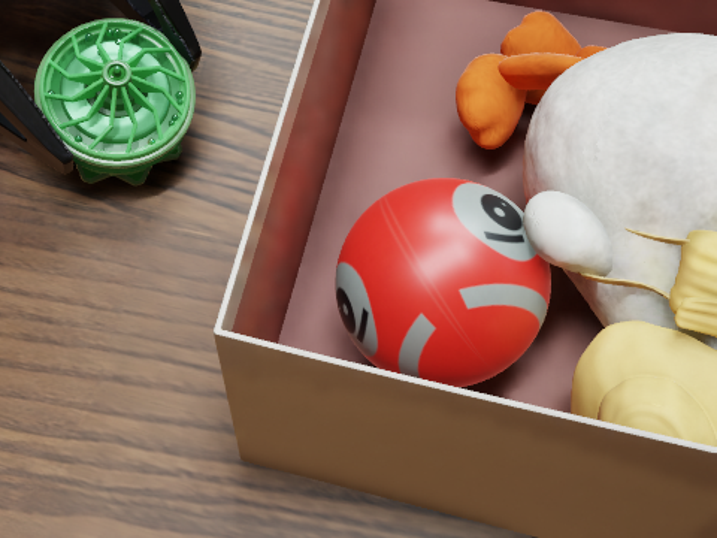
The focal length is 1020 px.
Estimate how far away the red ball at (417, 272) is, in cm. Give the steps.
True span ~ 5.6 cm
Endpoints: (340, 253), (548, 305)
Apparent span = sqrt((548 - 340)**2 + (305 - 253)**2) = 214 px
Depth = focal length * true span / apparent span = 1020 * 5.6 / 214 = 26.7 cm
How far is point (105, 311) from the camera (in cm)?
32.4
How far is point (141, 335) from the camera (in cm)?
31.9
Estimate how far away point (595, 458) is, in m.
0.218
